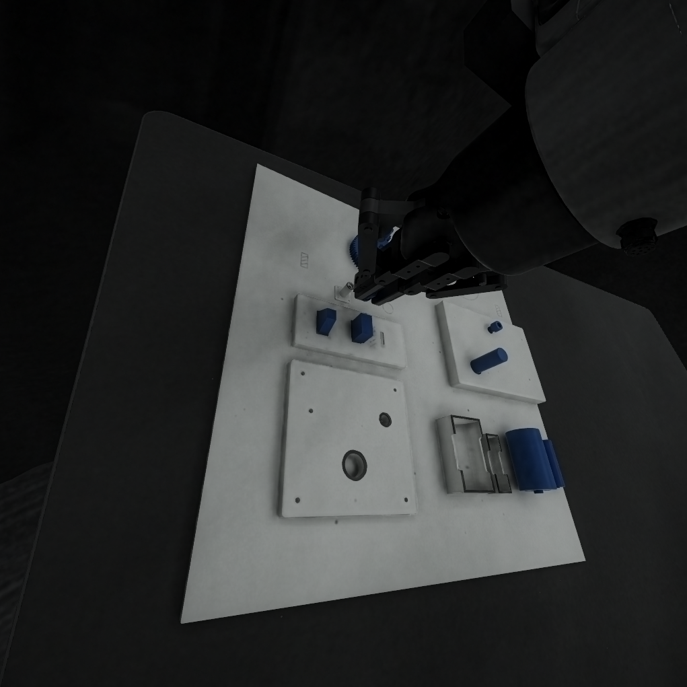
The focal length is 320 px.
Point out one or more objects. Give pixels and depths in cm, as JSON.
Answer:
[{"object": "blue peg", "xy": [497, 354], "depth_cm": 32.8}, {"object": "large blue cylinder", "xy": [523, 445], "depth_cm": 32.7}]

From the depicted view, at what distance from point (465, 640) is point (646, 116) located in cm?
32.8

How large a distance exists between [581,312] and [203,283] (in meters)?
0.69

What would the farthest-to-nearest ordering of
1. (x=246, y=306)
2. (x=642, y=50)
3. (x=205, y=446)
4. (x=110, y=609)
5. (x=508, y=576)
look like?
1. (x=508, y=576)
2. (x=246, y=306)
3. (x=205, y=446)
4. (x=110, y=609)
5. (x=642, y=50)

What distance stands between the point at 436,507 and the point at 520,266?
8.24 inches

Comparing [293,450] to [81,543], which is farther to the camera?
[293,450]

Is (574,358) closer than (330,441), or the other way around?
(330,441)

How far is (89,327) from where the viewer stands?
21.0 cm

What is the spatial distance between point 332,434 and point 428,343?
0.553 ft

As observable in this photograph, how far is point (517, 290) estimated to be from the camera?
1.763ft

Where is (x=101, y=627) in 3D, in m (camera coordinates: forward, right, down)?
(0.158, -0.119, 0.139)

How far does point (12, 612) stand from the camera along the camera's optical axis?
1.999 ft

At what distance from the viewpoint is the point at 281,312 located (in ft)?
0.92

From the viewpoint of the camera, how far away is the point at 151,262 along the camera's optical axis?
24.9cm

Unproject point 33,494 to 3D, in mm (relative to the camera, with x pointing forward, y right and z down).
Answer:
(687, -661, 321)

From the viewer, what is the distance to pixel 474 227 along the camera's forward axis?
6.06 inches

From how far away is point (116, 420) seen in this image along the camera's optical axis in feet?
0.64

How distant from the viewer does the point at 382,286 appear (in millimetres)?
254
